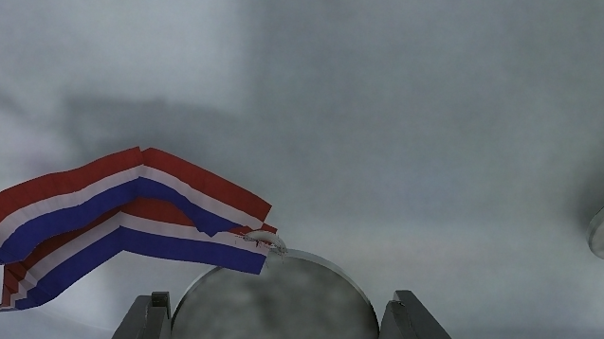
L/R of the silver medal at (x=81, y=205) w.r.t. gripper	left
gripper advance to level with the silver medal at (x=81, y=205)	0.7 centimetres
